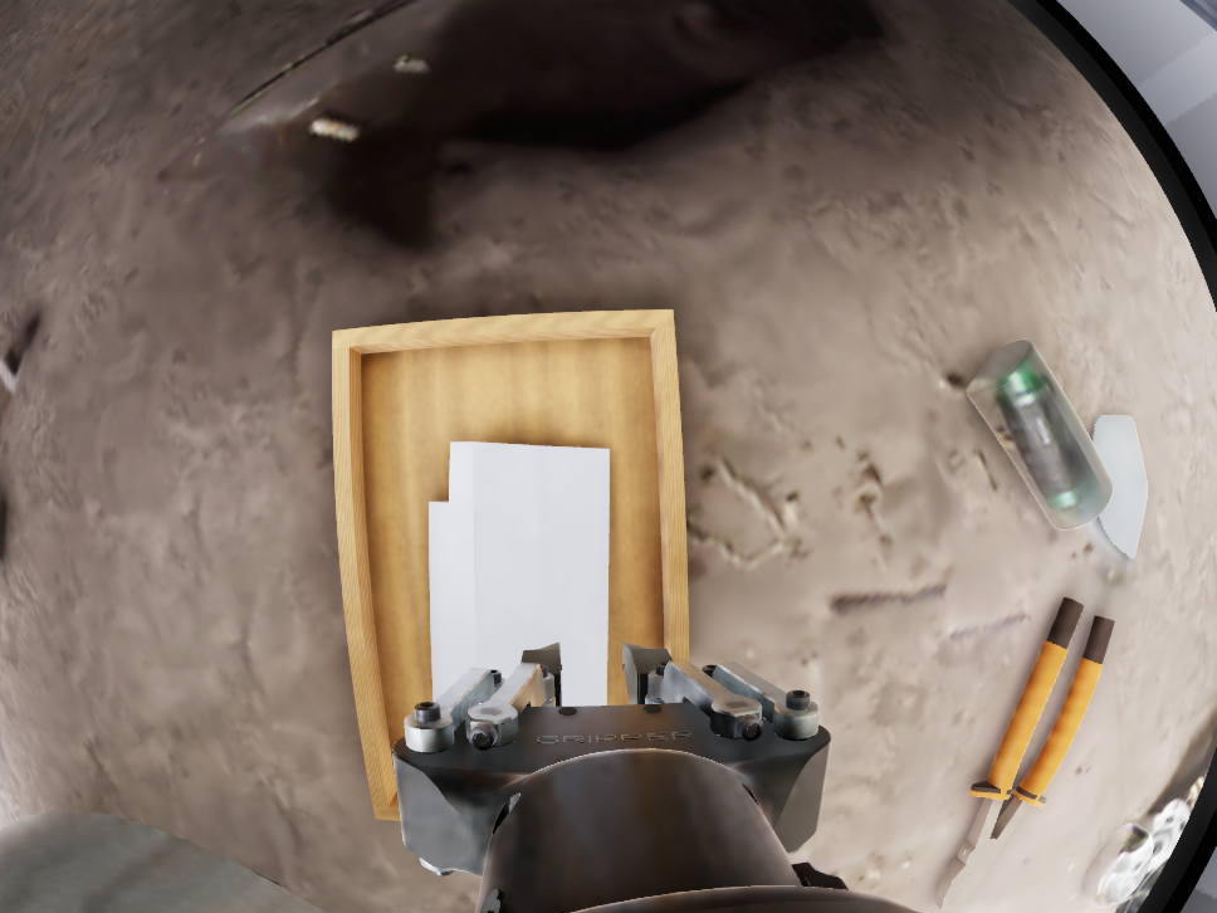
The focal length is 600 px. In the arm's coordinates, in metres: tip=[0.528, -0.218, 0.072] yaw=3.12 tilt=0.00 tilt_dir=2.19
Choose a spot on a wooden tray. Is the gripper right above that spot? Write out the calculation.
Wooden tray: pixel (671, 613)
Going straight down, the gripper lands at: (586, 629)
Error right in the picture ≈ 0.036 m
Error up in the picture ≈ 0.010 m
Picture right, in the arm's axes = (cos(yaw), sin(yaw)) = (cos(3.12), sin(3.12)) = (-1.000, 0.022)
Picture up, in the arm's axes = (-sin(yaw), cos(yaw)) = (-0.022, -1.000)
Move = error right · picture right + error up · picture up = 0.036 · (-1.000, 0.022) + 0.010 · (-0.022, -1.000) = (-0.036, -0.009) m
Goal = tip + move = (0.528, -0.218) + (-0.036, -0.009) = (0.492, -0.227) m
Length of the move = √((-0.036)² + (-0.009)²) = 0.037 m
Lined up (within 0.02 m)? 0.037 ≥ 0.02, so no
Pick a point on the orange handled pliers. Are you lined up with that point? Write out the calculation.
Orange handled pliers: pixel (1041, 772)
Going straight down, the gripper lands at: (586, 629)
Error right in the picture ≈ 0.284 m
Error up in the picture ≈ -0.117 m
Picture right, in the arm's axes = (cos(yaw), sin(yaw)) = (cos(3.12), sin(3.12)) = (-1.000, 0.022)
Picture up, in the arm's axes = (-sin(yaw), cos(yaw)) = (-0.022, -1.000)
Move = error right · picture right + error up · picture up = 0.284 · (-1.000, 0.022) + (-0.117) · (-0.022, -1.000) = (-0.281, 0.123) m
Goal = tip + move = (0.528, -0.218) + (-0.281, 0.123) = (0.247, -0.095) m
Length of the move = √((-0.281)² + 0.123²) = 0.307 m
Lined up (within 0.02 m)? 0.307 ≥ 0.02, so no
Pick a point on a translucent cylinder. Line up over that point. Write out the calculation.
Translucent cylinder: pixel (1061, 462)
Going straight down, the gripper lands at: (586, 629)
Error right in the picture ≈ 0.248 m
Error up in the picture ≈ 0.074 m
Picture right, in the arm's axes = (cos(yaw), sin(yaw)) = (cos(3.12), sin(3.12)) = (-1.000, 0.022)
Picture up, in the arm's axes = (-sin(yaw), cos(yaw)) = (-0.022, -1.000)
Move = error right · picture right + error up · picture up = 0.248 · (-1.000, 0.022) + 0.074 · (-0.022, -1.000) = (-0.250, -0.069) m
Goal = tip + move = (0.528, -0.218) + (-0.250, -0.069) = (0.278, -0.287) m
Length of the move = √((-0.250)² + (-0.069)²) = 0.259 m
Lined up already (within 0.02 m)? 0.259 ≥ 0.02, so no
